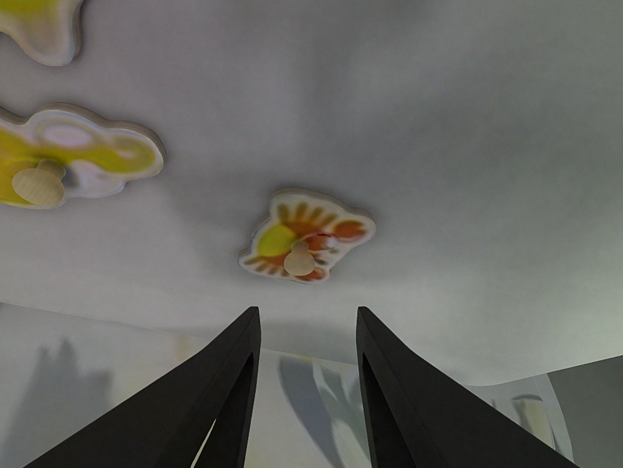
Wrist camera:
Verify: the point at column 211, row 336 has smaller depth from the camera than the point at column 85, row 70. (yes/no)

No.

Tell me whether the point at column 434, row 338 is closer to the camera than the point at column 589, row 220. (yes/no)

No.

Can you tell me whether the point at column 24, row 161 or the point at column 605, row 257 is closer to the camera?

The point at column 24, row 161.

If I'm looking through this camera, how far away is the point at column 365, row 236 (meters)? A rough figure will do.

Approx. 0.13 meters.

